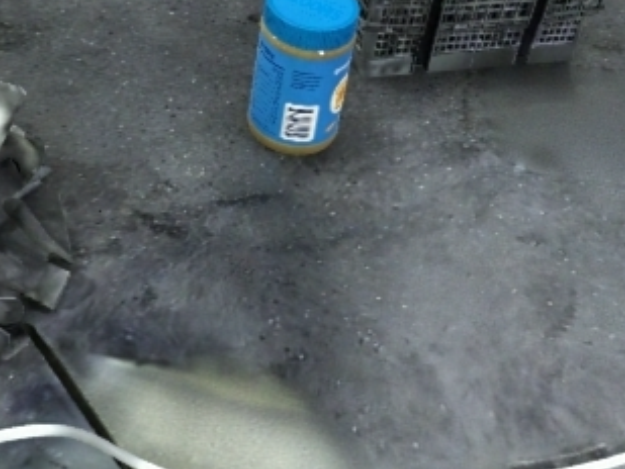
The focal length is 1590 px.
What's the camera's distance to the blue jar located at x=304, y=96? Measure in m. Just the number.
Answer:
1.24
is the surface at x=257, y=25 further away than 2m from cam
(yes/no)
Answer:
no
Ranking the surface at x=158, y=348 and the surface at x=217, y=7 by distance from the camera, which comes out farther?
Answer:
surface at x=217, y=7
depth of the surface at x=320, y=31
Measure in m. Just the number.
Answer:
1.20
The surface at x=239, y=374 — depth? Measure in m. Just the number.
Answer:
1.11
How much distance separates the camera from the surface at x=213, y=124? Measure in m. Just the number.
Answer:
1.30
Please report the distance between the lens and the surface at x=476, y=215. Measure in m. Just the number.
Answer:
1.27
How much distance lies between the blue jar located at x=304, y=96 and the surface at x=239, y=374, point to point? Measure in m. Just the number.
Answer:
0.25
